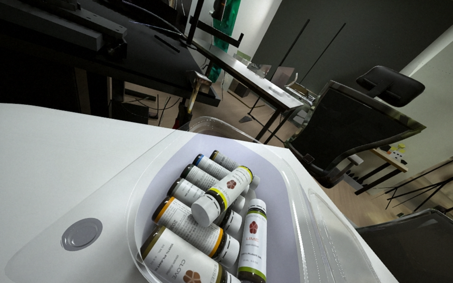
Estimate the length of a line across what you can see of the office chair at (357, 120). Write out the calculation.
True span ~ 50.6 cm
Opposite edges: (332, 80), (374, 148)
Span in pixels = sqrt((374 - 332)**2 + (148 - 80)**2) = 80 px
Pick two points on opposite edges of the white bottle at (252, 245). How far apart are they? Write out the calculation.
True span ~ 2.4 cm
Opposite edges: (241, 245), (266, 246)
Span in pixels = sqrt((266 - 241)**2 + (246 - 245)**2) = 25 px
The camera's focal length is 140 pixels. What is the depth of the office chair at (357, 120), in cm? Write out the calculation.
Depth = focal length * true span / span in pixels = 140 * 50.6 / 80 = 88.5 cm
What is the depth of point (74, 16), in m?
0.227
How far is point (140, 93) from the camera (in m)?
1.483
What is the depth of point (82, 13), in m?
0.245
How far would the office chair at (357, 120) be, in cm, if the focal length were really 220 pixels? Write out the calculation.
Depth = focal length * true span / span in pixels = 220 * 50.6 / 80 = 139.2 cm
